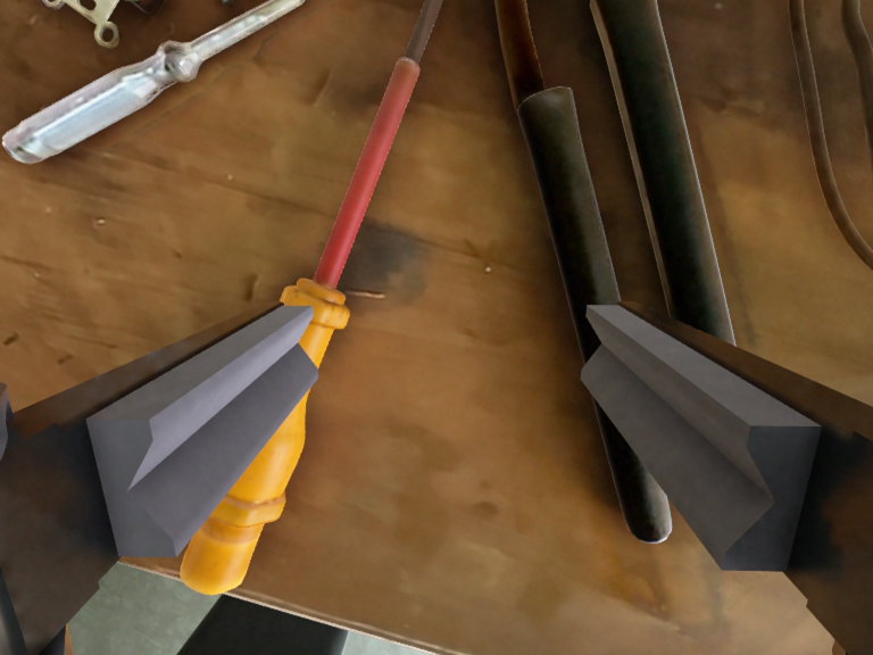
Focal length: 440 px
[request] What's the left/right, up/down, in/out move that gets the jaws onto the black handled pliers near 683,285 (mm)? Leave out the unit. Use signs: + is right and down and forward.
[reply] (82, -6, 40)
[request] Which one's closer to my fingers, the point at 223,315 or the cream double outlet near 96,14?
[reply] point at 223,315
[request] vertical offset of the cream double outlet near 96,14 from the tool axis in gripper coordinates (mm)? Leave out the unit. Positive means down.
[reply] -99
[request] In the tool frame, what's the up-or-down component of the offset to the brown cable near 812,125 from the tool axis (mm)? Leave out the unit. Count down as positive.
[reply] -60
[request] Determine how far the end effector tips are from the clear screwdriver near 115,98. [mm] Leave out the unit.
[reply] 153
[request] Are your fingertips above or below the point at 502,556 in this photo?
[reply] above
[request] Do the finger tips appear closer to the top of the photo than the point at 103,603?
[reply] yes
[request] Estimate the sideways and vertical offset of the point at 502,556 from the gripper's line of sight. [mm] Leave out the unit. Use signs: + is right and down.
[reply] (23, 107)
